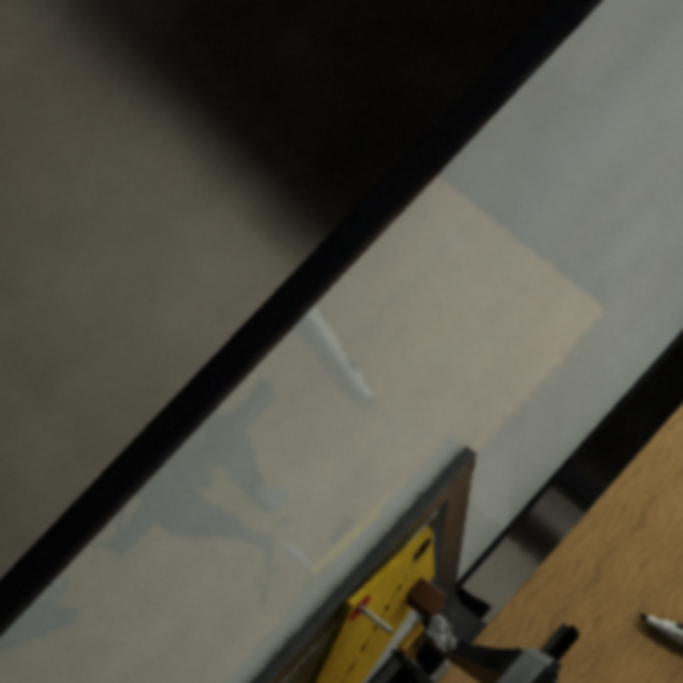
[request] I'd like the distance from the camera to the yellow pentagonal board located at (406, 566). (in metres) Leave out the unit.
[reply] 2.38
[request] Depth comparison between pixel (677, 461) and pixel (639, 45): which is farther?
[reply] pixel (677, 461)
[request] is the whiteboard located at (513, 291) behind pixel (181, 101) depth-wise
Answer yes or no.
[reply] no
